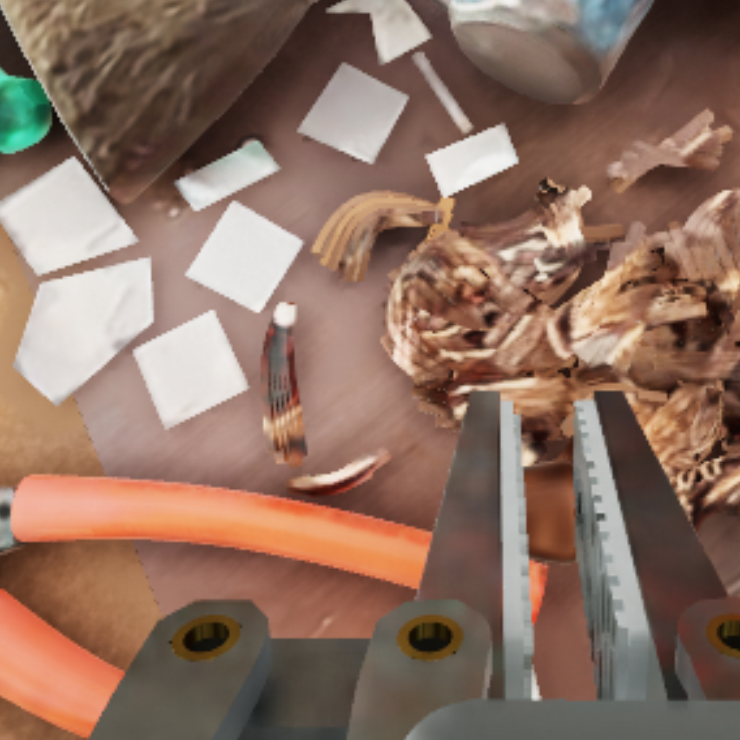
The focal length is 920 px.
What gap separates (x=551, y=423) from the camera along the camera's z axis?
0.19 metres

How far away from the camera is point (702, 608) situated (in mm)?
87

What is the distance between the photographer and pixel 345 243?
0.661 feet

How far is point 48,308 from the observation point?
214 millimetres

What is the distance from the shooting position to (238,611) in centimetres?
9.3

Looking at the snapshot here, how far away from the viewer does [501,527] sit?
0.364 feet

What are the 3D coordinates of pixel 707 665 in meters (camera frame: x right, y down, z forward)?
(0.029, 0.025, 0.081)

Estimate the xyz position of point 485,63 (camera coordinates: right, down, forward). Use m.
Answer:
(0.026, -0.069, 0.197)

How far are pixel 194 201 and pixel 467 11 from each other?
0.250ft

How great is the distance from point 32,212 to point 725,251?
0.16 meters

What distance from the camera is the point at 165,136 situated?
198mm

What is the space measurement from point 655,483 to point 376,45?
136 millimetres

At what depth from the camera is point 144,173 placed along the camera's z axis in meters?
0.20

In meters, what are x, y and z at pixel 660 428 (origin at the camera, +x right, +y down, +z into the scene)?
(0.059, 0.012, 0.184)

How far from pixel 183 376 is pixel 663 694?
141mm

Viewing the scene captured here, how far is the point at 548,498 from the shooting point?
5.74 inches
